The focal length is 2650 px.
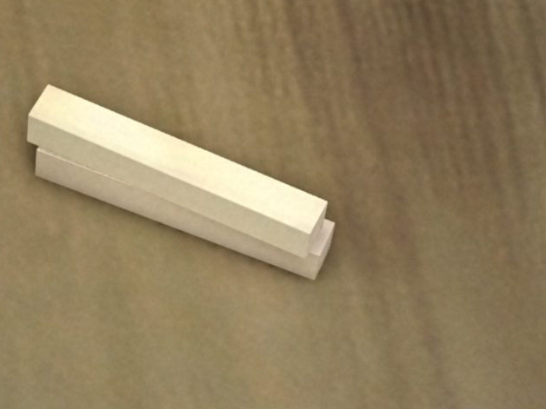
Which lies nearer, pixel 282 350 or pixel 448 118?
pixel 282 350

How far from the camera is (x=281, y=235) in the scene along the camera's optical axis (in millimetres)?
586

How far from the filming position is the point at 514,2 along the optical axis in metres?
0.654

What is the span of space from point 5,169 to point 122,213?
0.095 feet

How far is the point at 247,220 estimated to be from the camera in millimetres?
588

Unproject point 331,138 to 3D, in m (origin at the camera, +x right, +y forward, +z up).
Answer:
(0.014, 0.624, 0.016)

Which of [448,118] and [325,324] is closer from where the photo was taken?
[325,324]

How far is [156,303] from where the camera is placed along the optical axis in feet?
1.939

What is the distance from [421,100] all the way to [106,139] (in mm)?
85

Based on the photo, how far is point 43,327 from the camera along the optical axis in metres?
0.584

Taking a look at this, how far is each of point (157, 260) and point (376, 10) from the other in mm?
94

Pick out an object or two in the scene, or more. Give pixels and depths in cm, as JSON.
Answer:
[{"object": "light wooden stick", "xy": [80, 128], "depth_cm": 59.1}]

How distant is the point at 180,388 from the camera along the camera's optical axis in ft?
1.899

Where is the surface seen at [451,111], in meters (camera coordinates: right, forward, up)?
(0.043, 0.632, 0.022)

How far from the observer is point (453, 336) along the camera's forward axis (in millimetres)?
594

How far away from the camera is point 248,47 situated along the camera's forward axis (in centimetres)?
63.7

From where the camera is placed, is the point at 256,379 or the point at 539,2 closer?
the point at 256,379
